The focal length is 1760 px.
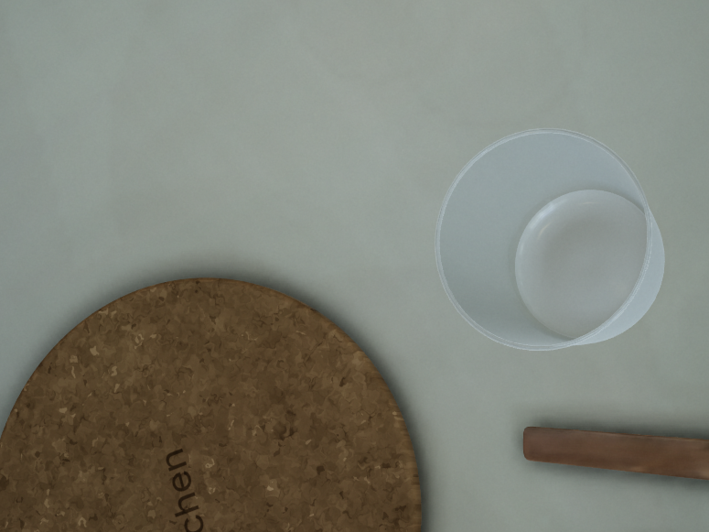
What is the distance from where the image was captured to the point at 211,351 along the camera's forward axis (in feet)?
2.33

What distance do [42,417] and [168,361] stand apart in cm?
6.2

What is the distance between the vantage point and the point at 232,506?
69.8cm

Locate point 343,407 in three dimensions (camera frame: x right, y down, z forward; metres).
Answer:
(-0.004, 0.055, 0.687)

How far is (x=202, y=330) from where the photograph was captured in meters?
0.71

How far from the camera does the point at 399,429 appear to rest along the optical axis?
678 mm

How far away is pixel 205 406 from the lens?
0.71 meters

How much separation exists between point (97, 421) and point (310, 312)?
0.337ft

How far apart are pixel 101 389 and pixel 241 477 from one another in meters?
0.07

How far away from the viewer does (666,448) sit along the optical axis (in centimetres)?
64.1

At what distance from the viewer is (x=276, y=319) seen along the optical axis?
70.2 cm

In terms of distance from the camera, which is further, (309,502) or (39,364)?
(39,364)

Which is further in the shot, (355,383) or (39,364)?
(39,364)

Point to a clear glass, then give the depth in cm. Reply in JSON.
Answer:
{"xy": [588, 240], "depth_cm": 66.7}

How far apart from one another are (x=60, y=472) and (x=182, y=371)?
68mm

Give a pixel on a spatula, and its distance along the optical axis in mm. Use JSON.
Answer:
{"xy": [643, 450], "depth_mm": 644}

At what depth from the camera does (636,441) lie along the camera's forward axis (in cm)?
64.6

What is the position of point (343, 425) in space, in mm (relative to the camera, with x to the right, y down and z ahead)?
(-4, 62, 686)
